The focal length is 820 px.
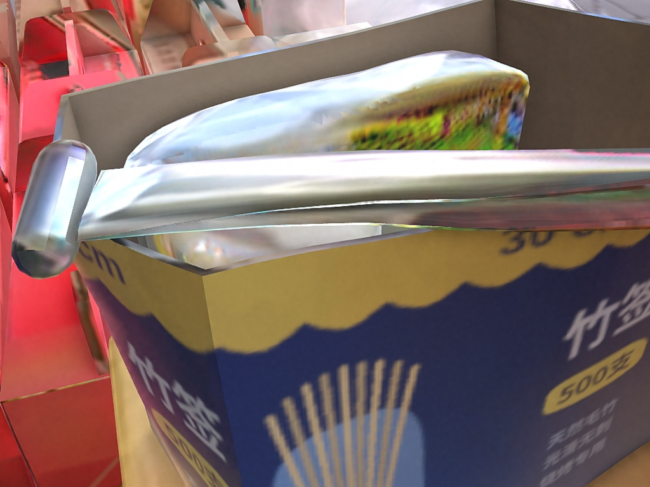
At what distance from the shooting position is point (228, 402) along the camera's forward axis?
201 mm

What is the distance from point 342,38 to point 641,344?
0.485ft

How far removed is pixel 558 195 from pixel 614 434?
0.149 m

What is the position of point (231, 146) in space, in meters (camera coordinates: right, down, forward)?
(-0.029, -0.030, 0.256)

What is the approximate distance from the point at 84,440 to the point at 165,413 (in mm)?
370

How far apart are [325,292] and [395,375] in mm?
40

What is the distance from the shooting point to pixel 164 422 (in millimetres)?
249

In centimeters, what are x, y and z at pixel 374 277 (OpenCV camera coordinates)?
(1.2, 0.8, 19.6)

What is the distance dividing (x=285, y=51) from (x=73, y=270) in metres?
0.316

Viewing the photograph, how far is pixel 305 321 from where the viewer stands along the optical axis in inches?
7.78

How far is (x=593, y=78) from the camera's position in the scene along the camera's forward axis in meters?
0.313

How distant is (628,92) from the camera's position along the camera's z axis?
12.04 inches

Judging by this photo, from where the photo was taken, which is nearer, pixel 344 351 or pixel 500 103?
pixel 344 351

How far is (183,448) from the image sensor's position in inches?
9.71

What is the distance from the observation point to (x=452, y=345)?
0.222m

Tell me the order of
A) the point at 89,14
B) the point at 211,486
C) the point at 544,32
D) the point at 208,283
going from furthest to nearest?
the point at 89,14 → the point at 544,32 → the point at 211,486 → the point at 208,283

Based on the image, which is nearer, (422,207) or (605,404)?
(422,207)

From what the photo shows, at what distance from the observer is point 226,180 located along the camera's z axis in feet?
0.640

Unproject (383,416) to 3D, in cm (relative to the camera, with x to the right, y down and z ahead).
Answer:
(1.6, 4.8, 22.8)

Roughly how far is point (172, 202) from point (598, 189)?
96 millimetres

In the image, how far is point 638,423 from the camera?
0.307 m

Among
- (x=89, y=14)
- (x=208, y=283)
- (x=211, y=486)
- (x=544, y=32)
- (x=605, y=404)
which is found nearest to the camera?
(x=208, y=283)

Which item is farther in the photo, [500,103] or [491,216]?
[500,103]
